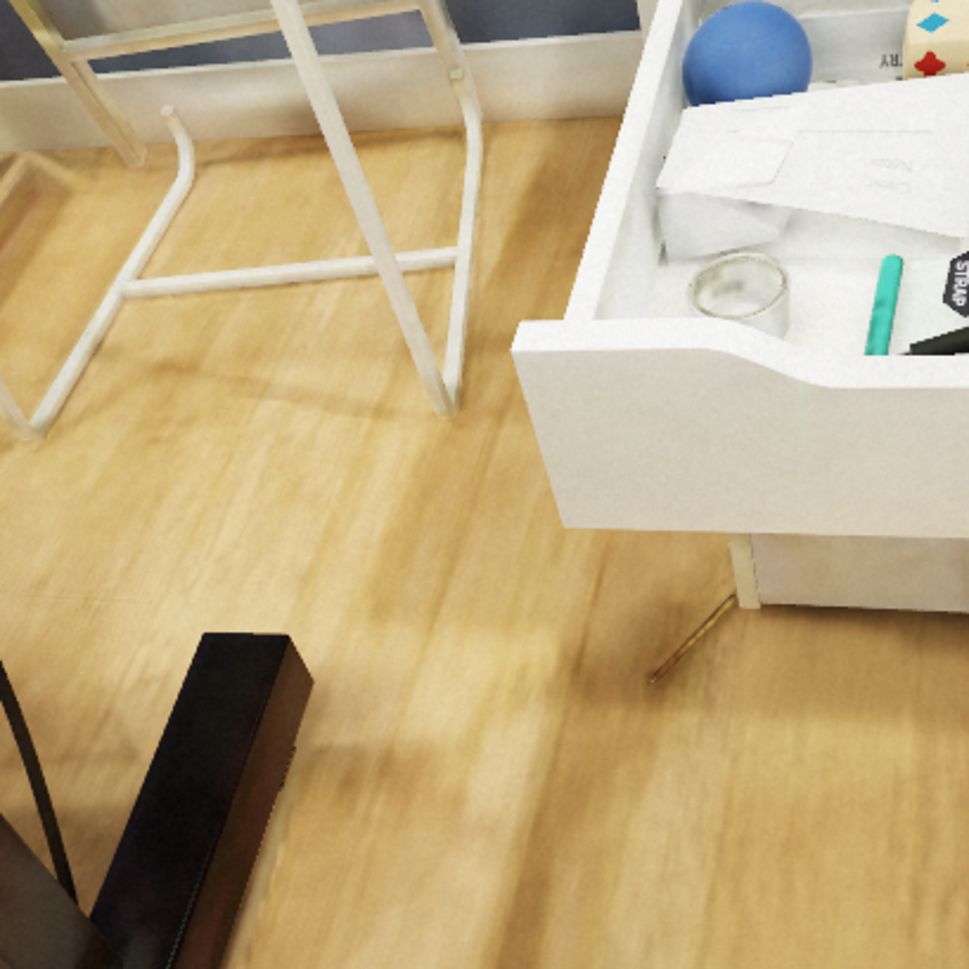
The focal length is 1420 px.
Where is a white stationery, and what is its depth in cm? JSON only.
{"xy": [901, 131], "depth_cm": 66.3}
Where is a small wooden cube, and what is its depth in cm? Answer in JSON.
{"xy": [937, 36], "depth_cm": 66.8}
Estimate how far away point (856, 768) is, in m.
1.052
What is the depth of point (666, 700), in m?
1.130
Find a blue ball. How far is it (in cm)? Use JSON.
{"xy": [745, 31], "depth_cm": 69.1}
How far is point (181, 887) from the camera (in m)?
0.942
